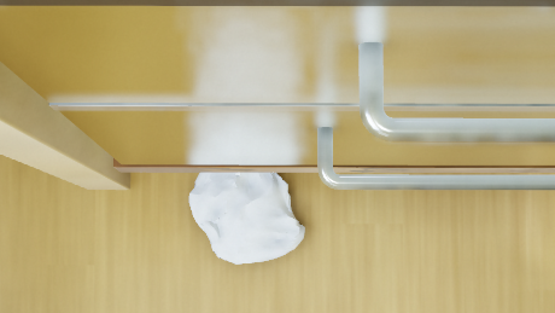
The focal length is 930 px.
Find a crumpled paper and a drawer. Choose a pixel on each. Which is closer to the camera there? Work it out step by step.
Crumpled paper: pixel (269, 231), depth ≈ 92.8 cm
Drawer: pixel (118, 54), depth ≈ 39.8 cm
Compare the depths: 39.8 < 92.8
Closer: drawer
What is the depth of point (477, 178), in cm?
59.4
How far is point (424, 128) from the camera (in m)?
0.372
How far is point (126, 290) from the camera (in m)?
0.962
